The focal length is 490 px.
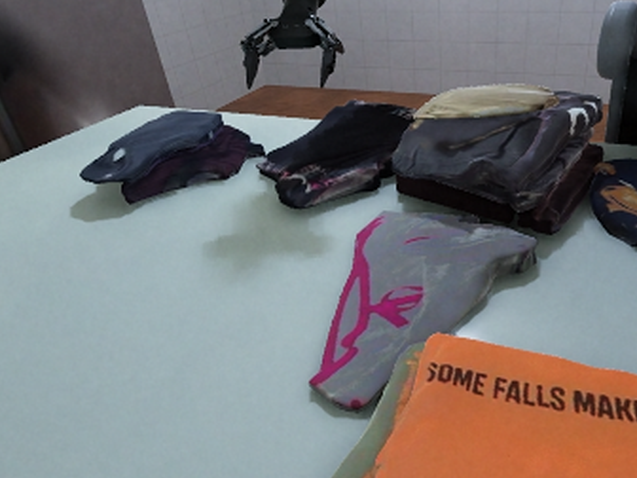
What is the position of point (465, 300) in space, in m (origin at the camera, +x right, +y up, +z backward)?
(0.165, -0.068, -0.521)

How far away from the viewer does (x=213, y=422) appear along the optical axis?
1.551 feet

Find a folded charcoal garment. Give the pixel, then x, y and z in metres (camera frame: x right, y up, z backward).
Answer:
(514, 164), at (0.256, 0.098, -0.590)

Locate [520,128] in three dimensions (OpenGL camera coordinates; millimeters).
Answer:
(295, 162, -658)

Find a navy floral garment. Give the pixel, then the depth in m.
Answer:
(615,194), 0.636 m

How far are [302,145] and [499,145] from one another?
381 mm

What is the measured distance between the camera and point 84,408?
0.517m

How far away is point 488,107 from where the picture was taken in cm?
70.4

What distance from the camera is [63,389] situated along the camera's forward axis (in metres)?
0.544

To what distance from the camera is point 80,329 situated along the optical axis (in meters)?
0.620

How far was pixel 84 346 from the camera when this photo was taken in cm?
59.4

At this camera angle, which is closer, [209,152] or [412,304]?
[412,304]

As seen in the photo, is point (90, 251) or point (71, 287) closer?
point (71, 287)

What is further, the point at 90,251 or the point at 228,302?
the point at 90,251

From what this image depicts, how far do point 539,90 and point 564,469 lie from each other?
654mm

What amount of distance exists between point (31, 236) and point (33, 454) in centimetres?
43.4

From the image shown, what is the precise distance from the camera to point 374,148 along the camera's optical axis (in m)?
0.827

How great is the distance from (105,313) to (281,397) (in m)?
0.269

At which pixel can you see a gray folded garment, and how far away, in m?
(406, 298), 0.543 m

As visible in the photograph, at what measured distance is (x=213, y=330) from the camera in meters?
0.576
